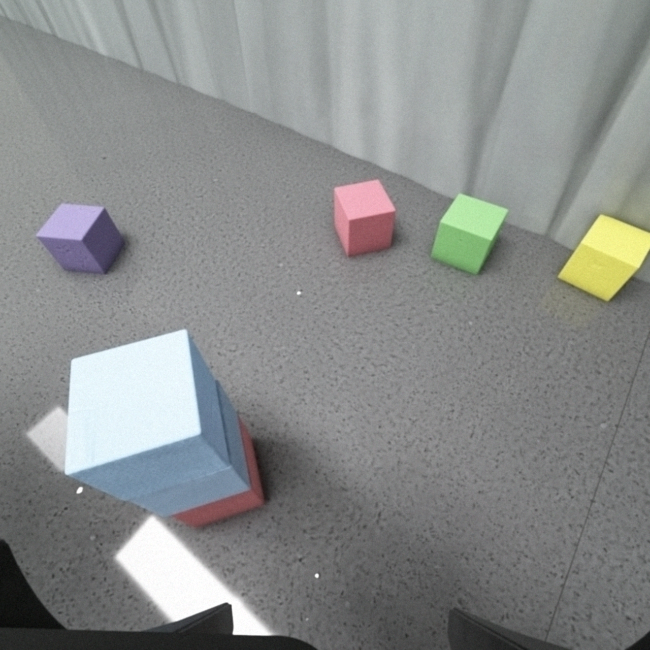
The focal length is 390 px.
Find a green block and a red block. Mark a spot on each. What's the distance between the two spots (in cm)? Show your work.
Green block: at (484, 222), depth ≈ 40.2 cm
Red block: at (364, 232), depth ≈ 42.6 cm
Difference in the image plane ≈ 12.0 cm
Depth difference = 42.6 - 40.2 = 2.4 cm
Distance = sqrt(difference in the image plane^2 + depth difference^2) = sqrt(12.0^2 + 2.4^2) = 12.2 cm
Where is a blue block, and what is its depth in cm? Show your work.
Position in the image: (155, 433)
Edge pixels: (67, 438), (217, 398)
Span in pixels = sqrt((217 - 67)^2 + (438 - 398)^2) = 155 px
Actual span ≈ 7.1 cm
Depth = focal length * actual span / span in pixels = 390 * 7.1 / 155 = 17.9 cm
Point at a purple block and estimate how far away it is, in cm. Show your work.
Position in the image: (71, 238)
Edge pixels: (61, 266), (106, 210)
Span in pixels = sqrt((106 - 61)^2 + (266 - 210)^2) = 72 px
Actual span ≈ 8.2 cm
Depth = focal length * actual span / span in pixels = 390 * 8.2 / 72 = 44.4 cm
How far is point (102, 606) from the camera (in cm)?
27.0
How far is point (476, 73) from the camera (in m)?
0.391
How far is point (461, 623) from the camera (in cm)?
12.0
